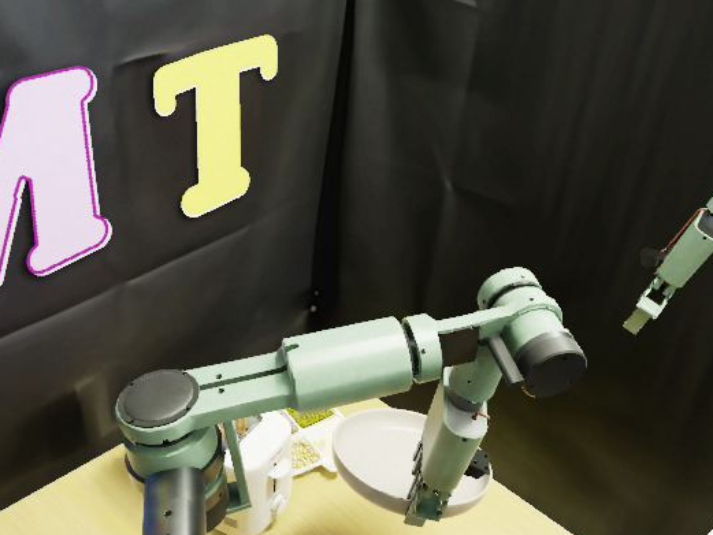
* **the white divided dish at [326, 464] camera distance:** 125 cm
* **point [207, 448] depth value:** 59 cm
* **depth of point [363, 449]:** 99 cm
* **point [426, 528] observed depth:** 118 cm
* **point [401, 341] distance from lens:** 58 cm
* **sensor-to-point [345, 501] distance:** 121 cm
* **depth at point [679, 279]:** 106 cm
